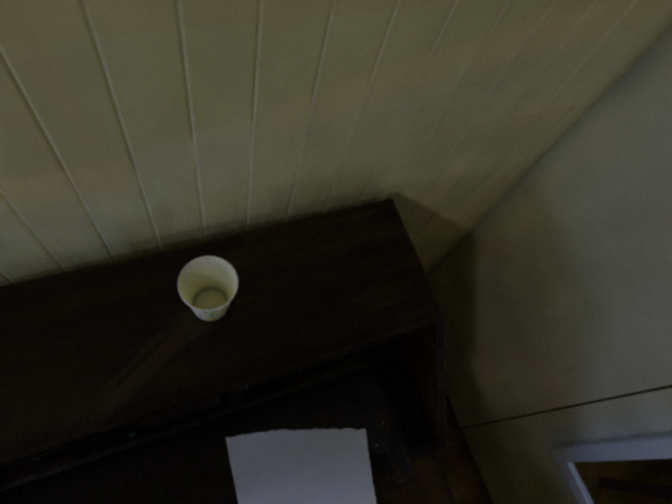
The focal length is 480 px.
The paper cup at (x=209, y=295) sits 838 mm from the camera.
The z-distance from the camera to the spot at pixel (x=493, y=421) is 1666 mm.
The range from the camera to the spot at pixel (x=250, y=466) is 975 mm.
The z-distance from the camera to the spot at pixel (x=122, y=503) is 908 mm.
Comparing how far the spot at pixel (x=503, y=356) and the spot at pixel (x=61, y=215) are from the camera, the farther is the spot at pixel (x=503, y=356).
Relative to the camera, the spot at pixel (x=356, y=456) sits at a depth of 1021 mm.
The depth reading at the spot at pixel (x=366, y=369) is 1107 mm.
